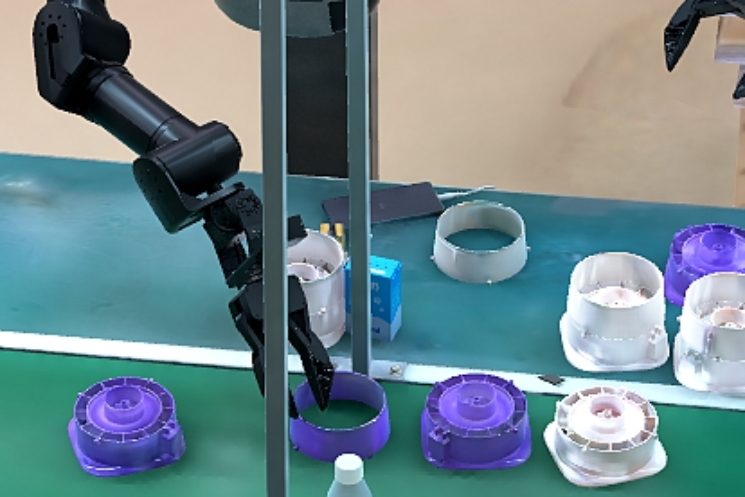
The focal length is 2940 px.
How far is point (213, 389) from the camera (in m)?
3.768
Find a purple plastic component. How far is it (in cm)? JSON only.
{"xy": [355, 388], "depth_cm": 373.1}
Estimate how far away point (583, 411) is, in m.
3.657
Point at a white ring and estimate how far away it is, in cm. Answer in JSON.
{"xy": [511, 260], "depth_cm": 392.9}
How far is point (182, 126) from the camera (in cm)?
368.0
